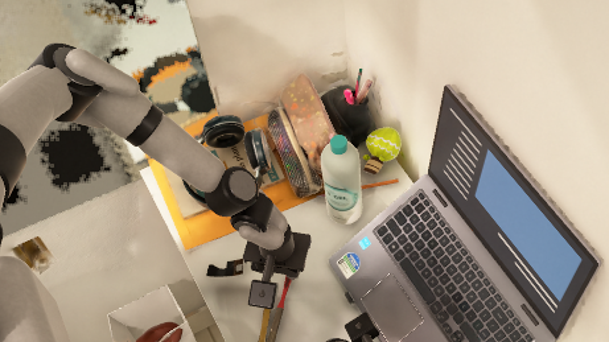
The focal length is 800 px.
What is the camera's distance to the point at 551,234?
1.084 m

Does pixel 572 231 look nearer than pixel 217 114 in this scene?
Yes

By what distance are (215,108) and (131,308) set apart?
57.3 centimetres

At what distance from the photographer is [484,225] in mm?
1256

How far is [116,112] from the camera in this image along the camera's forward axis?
3.630ft

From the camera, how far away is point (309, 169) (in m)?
1.499

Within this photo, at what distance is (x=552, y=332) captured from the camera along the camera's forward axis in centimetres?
118.3

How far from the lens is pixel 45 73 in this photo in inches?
40.10

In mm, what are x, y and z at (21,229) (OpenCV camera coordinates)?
(-543, 112, 1575)

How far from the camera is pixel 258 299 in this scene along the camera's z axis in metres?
1.262

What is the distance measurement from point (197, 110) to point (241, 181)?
413mm

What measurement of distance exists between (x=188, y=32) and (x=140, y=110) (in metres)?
0.324

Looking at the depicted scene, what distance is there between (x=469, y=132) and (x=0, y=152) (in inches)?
25.63

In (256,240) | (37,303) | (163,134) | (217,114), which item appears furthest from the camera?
(217,114)

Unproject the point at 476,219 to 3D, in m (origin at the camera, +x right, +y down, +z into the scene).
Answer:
(0.275, 0.078, 1.274)

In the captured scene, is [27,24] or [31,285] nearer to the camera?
[31,285]

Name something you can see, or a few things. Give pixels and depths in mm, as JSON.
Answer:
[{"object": "pouch", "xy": [315, 130], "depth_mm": 1497}, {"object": "headphones", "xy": [231, 128], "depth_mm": 1514}, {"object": "lime green ornament", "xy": [378, 147], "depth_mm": 1516}, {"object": "yellow envelope", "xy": [197, 235], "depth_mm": 1489}, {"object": "green plastic bottle", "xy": [336, 171], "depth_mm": 1336}, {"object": "grey laptop", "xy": [437, 259], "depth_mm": 1318}]

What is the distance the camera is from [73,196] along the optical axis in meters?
1.573
